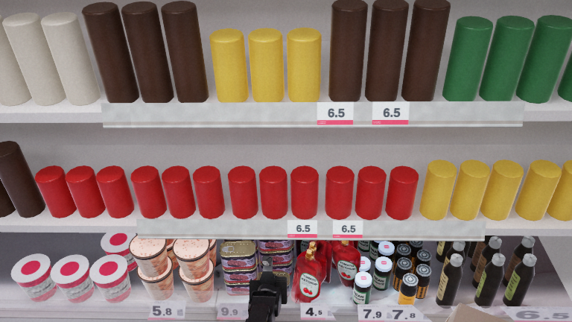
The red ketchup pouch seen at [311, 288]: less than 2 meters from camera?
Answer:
Yes
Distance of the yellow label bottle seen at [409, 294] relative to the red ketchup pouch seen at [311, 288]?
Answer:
About 0.27 meters
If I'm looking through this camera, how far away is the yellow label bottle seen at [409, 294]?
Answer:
About 1.31 meters
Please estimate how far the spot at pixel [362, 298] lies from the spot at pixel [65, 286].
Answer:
About 0.83 meters
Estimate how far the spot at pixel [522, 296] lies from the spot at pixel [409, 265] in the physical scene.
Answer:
About 0.31 meters
